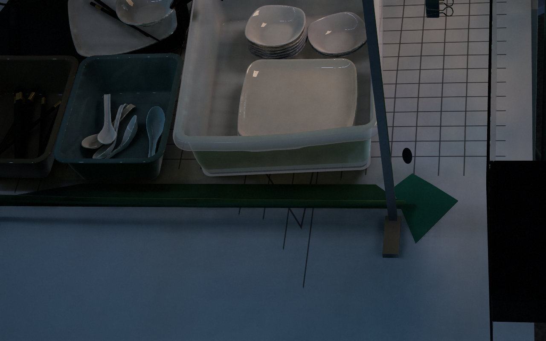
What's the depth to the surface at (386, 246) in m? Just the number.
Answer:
2.40
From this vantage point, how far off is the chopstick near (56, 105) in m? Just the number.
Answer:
2.75
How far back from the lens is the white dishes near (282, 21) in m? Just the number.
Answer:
2.79
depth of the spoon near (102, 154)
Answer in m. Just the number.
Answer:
2.63
